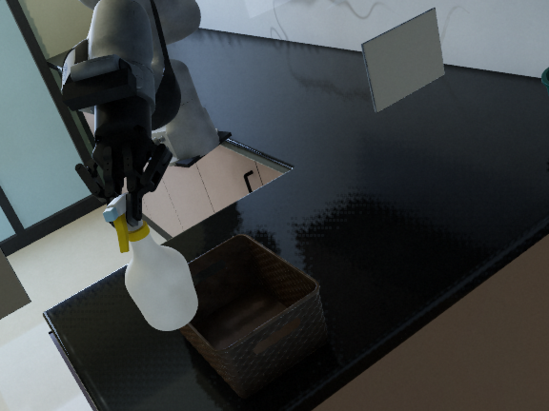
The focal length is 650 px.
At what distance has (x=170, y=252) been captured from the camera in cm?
85.3

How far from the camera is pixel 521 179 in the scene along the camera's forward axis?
119.1 centimetres

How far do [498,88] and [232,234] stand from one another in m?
0.737

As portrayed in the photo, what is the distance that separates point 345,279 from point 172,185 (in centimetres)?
152.0

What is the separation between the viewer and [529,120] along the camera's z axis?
1.369m

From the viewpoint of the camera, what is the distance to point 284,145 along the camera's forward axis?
5.248ft

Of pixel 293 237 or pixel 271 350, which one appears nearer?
pixel 271 350

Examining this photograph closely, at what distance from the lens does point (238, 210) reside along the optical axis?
138.0cm

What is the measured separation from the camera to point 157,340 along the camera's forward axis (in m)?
1.078

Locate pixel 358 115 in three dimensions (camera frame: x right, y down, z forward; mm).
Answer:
(210, -225, 1627)

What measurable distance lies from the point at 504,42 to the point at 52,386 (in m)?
1.946

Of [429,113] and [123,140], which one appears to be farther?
[429,113]

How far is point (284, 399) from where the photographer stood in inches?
35.12

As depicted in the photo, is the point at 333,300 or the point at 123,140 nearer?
the point at 123,140

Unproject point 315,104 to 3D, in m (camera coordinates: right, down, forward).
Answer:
(0.113, -0.277, 1.769)

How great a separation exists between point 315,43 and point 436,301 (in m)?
1.423

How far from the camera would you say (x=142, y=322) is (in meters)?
1.130
